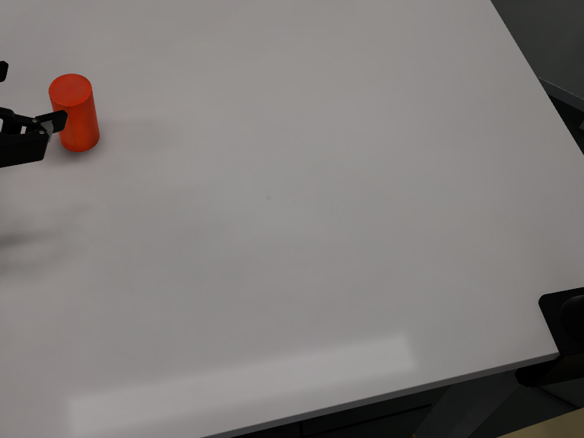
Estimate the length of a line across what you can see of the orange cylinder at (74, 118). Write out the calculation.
Physical span: about 9.1 cm
Edge pixels: (67, 73), (80, 152)
Span in the image = sqrt((80 - 67)^2 + (152 - 73)^2) = 80 px
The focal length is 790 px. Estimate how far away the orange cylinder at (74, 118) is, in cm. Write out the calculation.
Depth = focal length * physical span / span in the image = 790 * 9.1 / 80 = 89.9 cm
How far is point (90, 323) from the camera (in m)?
0.778
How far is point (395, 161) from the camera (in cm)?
89.5
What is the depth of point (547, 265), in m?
0.829
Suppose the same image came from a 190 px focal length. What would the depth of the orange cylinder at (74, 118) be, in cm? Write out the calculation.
Depth = focal length * physical span / span in the image = 190 * 9.1 / 80 = 21.6 cm
